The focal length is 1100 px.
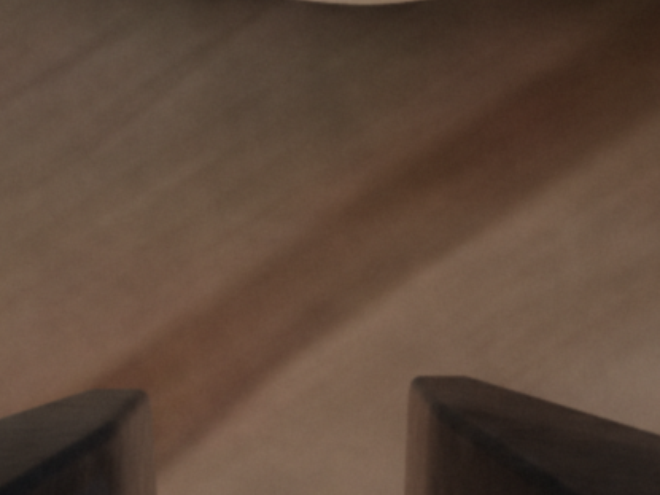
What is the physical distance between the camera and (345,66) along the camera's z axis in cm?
14.3

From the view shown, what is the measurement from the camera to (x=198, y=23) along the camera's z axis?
14.7 centimetres

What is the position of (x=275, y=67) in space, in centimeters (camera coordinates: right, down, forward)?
(-0.7, -2.3, 14.4)

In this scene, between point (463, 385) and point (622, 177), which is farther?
point (622, 177)

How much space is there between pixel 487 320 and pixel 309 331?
21mm

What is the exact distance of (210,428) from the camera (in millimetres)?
130

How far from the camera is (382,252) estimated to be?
135 mm

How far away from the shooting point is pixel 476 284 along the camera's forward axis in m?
0.133

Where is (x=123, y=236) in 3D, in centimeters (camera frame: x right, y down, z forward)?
(-2.6, -0.1, 13.8)

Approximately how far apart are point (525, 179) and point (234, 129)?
0.123 ft

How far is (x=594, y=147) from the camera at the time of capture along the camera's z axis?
13.7cm

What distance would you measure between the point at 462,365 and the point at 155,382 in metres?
0.037

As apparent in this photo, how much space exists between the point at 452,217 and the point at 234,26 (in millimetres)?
39

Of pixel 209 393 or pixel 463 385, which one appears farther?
pixel 209 393

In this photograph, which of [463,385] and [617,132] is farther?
[617,132]

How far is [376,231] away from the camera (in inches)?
5.35

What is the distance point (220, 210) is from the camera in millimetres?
138

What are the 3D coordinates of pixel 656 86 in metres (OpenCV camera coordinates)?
(0.041, -0.020, 0.139)

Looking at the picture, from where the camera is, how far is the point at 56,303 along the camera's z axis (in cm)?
13.6

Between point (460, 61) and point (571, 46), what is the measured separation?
0.047 ft
